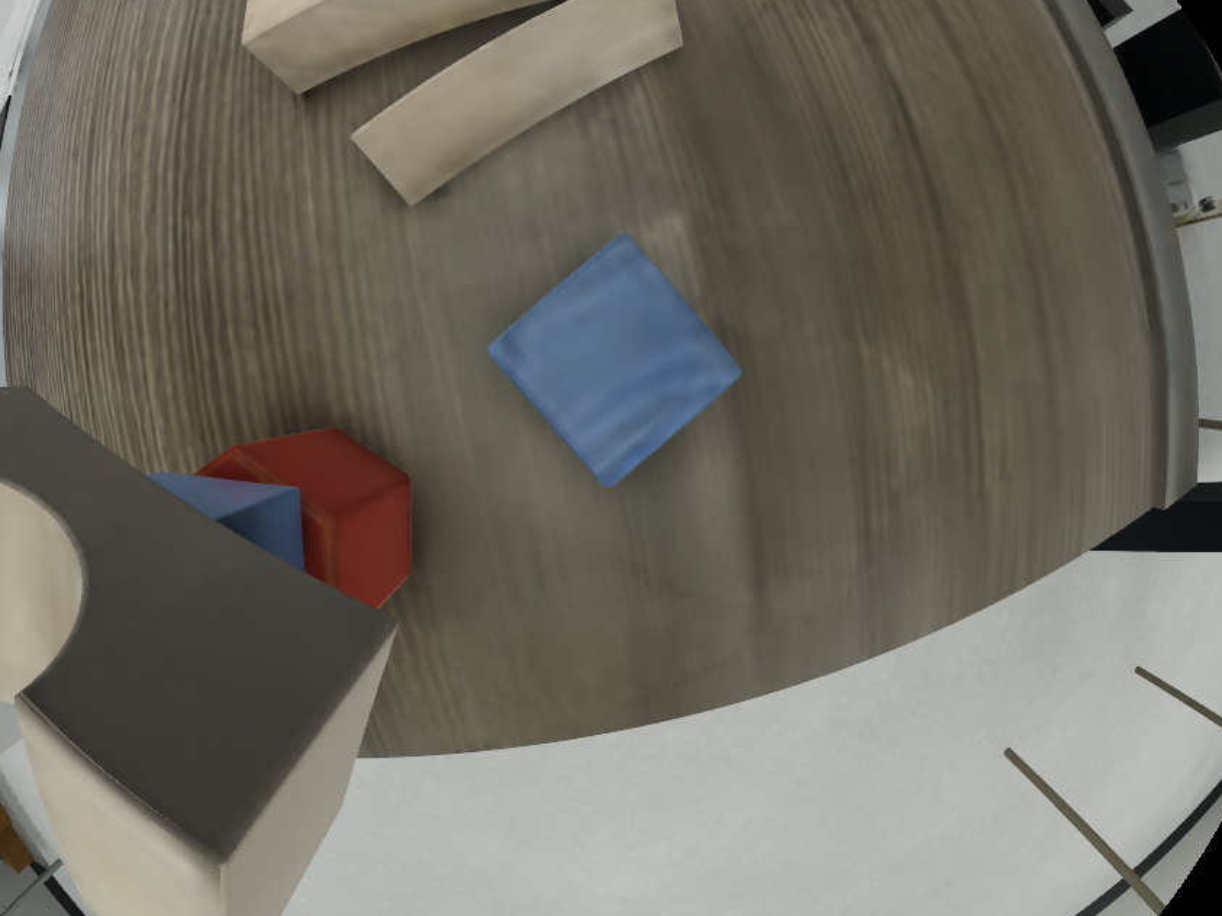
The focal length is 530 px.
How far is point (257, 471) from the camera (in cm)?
7.4
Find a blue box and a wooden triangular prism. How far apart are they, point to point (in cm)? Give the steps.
Blue box: pixel (626, 332), depth ≈ 7.8 cm
Wooden triangular prism: pixel (422, 144), depth ≈ 9.3 cm
Difference in the image plane ≈ 5.9 cm
Depth difference = 9.3 − 7.8 = 1.5 cm
Straight-line distance = √(difference in the image plane² + depth difference²) = √(5.9² + 1.5²) = 6.1 cm
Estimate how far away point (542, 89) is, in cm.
9.4
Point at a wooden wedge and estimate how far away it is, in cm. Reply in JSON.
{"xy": [373, 10], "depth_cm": 8.4}
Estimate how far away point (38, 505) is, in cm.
2.9
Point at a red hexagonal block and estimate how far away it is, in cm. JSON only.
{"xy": [348, 548], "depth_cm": 8.0}
